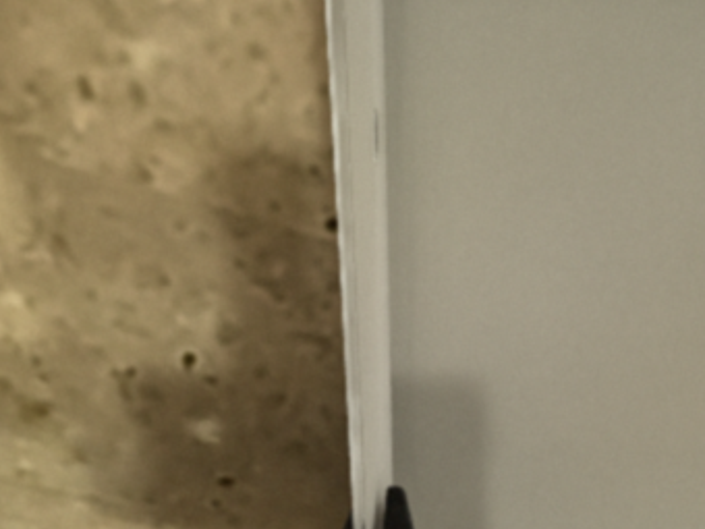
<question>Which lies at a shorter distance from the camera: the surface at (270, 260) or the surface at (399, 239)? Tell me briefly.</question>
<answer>The surface at (399, 239), it seems.</answer>
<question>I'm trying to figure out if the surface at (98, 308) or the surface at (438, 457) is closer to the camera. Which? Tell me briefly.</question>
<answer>The surface at (438, 457), by the look of it.</answer>
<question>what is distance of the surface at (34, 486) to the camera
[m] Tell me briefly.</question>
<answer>Estimated at 0.207 m.</answer>
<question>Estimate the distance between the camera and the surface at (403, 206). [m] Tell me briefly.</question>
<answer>Close to 0.143 m.</answer>
